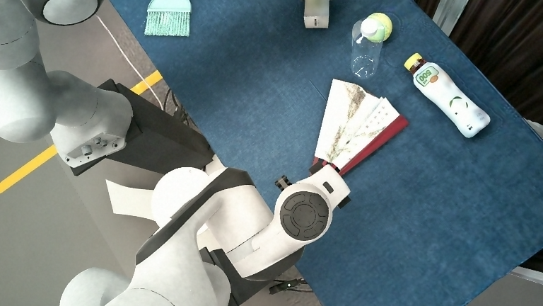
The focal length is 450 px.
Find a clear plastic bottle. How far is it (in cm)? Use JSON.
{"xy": [365, 47], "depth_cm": 87.2}
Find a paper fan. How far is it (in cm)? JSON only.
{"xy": [358, 115], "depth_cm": 105.2}
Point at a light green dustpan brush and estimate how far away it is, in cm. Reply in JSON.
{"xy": [153, 6], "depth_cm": 118.3}
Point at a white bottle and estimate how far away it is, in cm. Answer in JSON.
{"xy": [449, 92], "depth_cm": 97.1}
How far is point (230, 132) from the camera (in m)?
1.099
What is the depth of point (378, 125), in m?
1.026
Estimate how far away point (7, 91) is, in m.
0.764
